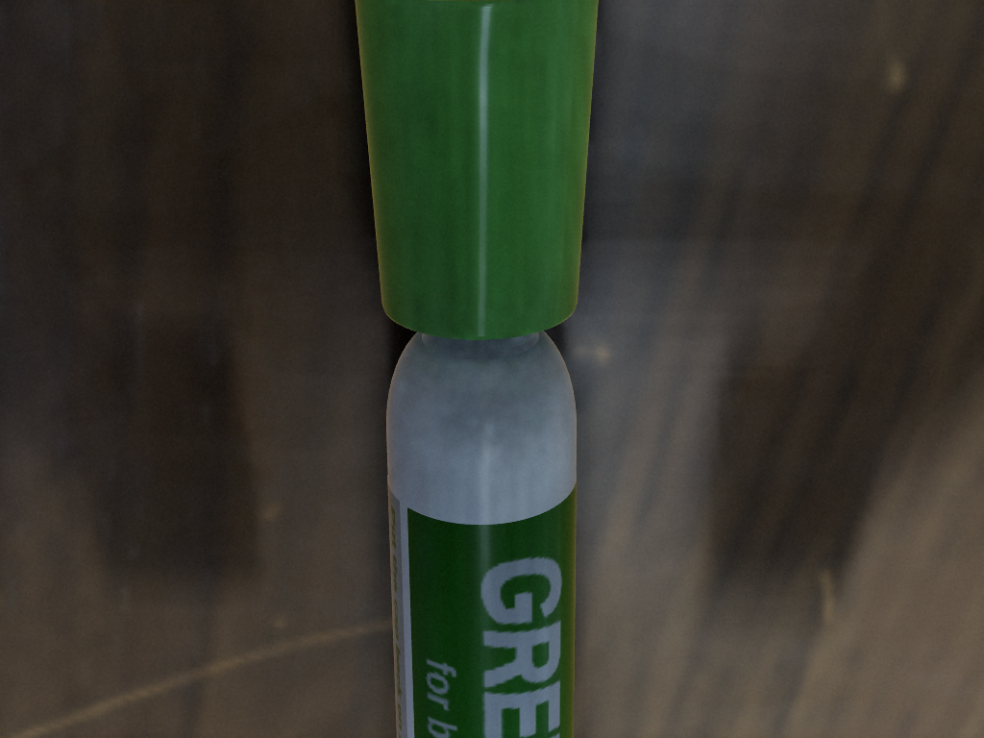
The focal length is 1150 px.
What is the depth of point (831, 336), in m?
0.10
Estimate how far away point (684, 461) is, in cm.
10.8
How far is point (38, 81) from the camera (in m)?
0.09
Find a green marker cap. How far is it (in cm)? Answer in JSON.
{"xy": [438, 140], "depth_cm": 7.8}
